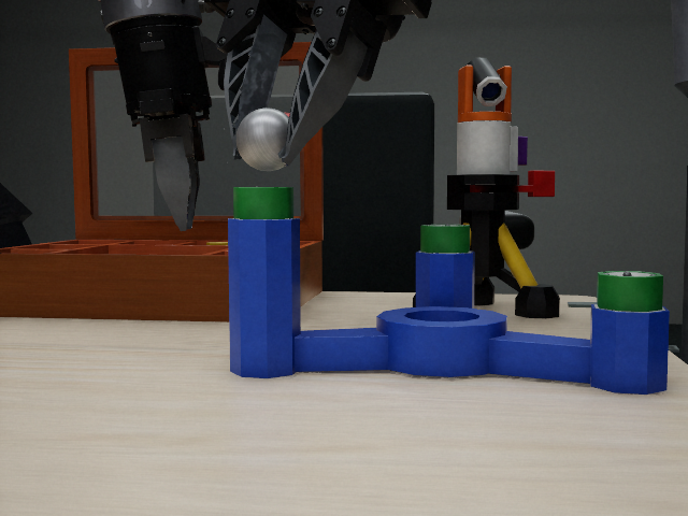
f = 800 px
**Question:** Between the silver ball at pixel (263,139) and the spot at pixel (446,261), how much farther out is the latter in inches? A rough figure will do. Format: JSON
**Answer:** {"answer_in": 3}

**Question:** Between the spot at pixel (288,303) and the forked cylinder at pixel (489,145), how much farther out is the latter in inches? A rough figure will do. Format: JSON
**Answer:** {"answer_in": 8}

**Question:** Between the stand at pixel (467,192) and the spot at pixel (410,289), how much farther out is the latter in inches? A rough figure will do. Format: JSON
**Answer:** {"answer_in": 23}

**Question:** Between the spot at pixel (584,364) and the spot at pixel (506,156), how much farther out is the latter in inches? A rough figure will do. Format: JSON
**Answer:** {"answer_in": 9}

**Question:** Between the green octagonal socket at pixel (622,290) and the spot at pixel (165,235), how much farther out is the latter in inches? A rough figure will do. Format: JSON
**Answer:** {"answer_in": 17}

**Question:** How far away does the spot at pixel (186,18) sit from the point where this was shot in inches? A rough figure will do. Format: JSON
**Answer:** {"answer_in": 24}

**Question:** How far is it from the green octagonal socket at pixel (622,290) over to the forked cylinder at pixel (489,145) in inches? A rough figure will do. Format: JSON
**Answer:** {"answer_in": 10}

